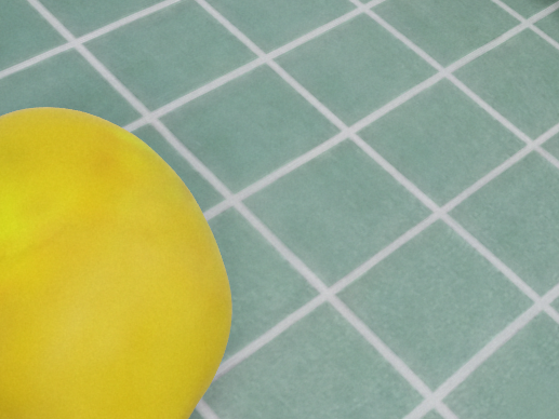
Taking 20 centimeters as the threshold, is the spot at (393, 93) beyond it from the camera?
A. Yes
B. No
A.
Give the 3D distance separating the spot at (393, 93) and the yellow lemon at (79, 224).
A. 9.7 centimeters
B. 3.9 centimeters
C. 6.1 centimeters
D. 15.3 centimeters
D.
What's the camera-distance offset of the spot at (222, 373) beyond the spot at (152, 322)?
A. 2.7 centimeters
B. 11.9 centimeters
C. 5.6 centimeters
C.
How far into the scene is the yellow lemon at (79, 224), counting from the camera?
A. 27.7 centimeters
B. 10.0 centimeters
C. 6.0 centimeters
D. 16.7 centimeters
D.
